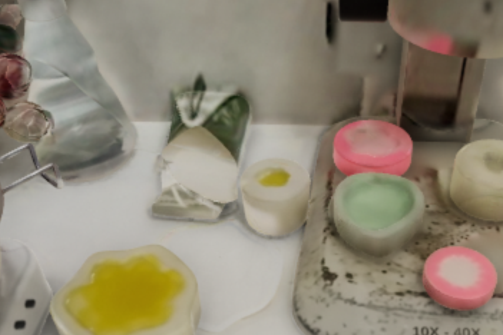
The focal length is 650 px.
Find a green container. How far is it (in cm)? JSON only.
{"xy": [361, 219], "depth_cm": 42.7}
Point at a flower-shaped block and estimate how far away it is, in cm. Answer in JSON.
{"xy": [148, 331], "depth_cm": 37.4}
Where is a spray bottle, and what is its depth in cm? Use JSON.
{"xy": [96, 133], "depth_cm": 49.4}
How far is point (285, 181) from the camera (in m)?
0.461
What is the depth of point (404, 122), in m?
0.506
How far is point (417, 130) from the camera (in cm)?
51.1
